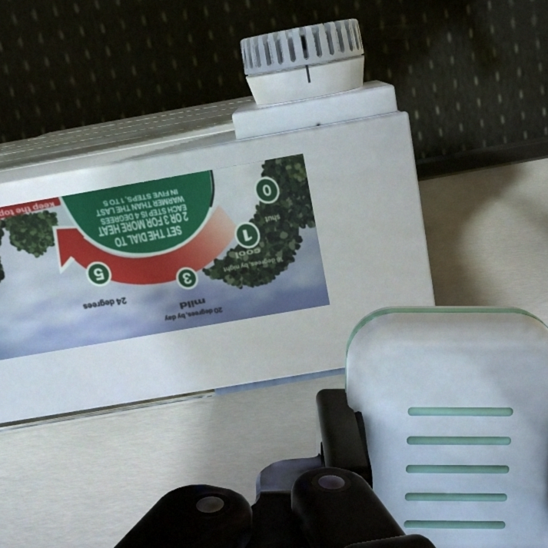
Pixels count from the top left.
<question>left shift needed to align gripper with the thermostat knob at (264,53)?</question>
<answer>Yes</answer>
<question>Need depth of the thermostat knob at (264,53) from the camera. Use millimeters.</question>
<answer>Approx. 375 mm</answer>
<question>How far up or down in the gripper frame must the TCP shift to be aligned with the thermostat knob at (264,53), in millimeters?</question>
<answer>Up: 81 mm</answer>
